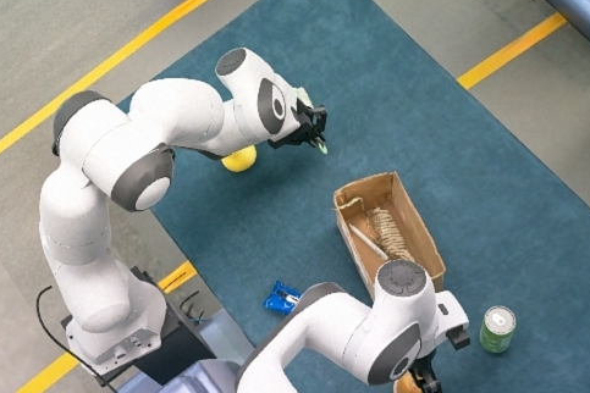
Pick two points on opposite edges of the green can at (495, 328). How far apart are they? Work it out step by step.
Actual span ≈ 5.5 cm
Opposite edges: (482, 324), (512, 334)
Span in the image = √((512 − 482)² + (334 − 324)²) = 32 px
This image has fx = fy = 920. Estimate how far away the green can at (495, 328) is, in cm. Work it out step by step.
Distance from the camera = focal length × actual span / span in the image = 920 × 5.5 / 32 = 158.1 cm
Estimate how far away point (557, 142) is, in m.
2.720
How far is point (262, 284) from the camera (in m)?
1.951
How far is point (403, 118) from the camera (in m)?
2.041
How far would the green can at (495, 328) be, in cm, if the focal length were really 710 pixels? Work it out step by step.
Distance from the camera = focal length × actual span / span in the image = 710 × 5.5 / 32 = 122.0 cm
